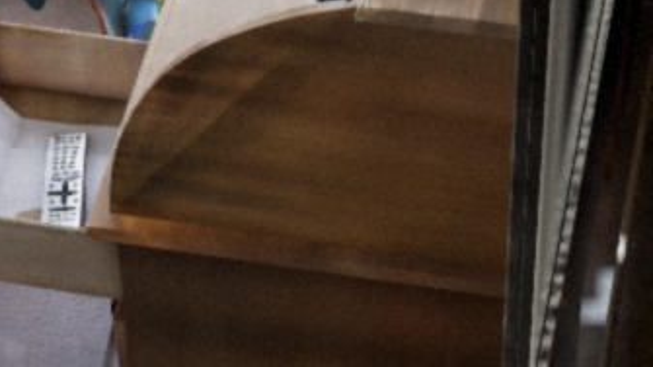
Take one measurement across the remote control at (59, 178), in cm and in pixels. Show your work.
Physical size ≈ 5.3 cm
Edge pixels: (44, 178), (85, 180)
Apparent size = √((85 - 44)² + (180 - 178)²) = 41 px
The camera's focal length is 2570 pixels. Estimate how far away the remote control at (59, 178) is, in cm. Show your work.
Distance = focal length × physical size / apparent size = 2570 × 5.3 / 41 = 332.2 cm
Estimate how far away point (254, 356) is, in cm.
313.2
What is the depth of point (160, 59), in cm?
319.4
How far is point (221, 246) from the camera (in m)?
2.97
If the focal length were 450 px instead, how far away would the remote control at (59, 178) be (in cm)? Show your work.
Distance = focal length × physical size / apparent size = 450 × 5.3 / 41 = 58.2 cm
